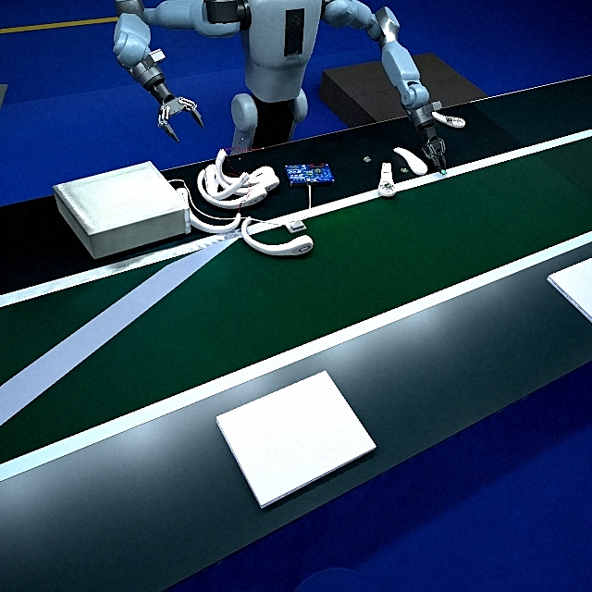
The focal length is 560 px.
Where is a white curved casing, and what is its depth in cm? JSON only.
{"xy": [215, 228], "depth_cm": 179.9}
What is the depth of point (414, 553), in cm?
198.1
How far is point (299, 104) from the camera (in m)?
2.145
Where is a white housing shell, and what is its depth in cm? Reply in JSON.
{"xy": [387, 169], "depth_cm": 213.3}
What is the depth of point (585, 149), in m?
2.447
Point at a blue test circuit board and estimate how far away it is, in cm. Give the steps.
Location: (326, 178)
Opposite edges: (286, 175), (331, 174)
Span in the image = sqrt((331 - 286)^2 + (175 - 174)^2) = 45 px
Actual span: about 17.0 cm
Distance from the camera = focal length * actual span / span in the image = 560 * 17.0 / 45 = 211.6 cm
